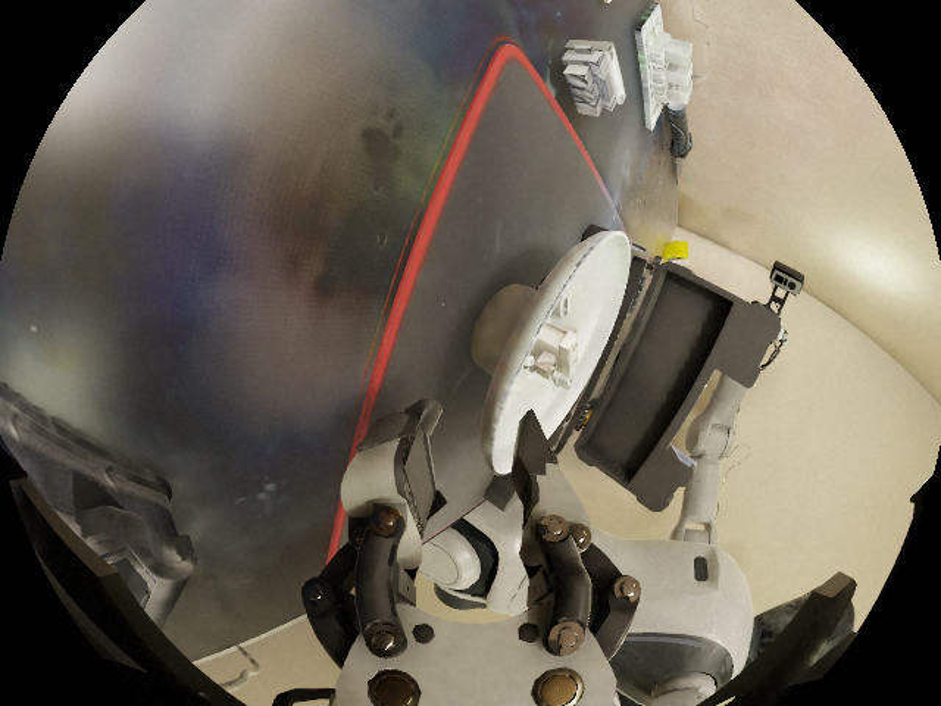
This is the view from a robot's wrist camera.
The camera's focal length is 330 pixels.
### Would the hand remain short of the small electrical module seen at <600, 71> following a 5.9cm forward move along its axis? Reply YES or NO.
YES

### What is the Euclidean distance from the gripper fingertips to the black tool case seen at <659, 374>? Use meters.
About 0.36m straight-line.

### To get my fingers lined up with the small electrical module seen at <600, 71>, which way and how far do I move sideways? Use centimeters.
My estimate is 6cm to the right.

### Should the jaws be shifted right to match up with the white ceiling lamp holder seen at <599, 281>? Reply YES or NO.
YES

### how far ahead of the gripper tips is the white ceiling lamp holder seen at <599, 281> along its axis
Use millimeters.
It's 80mm.

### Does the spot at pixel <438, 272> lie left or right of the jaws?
left

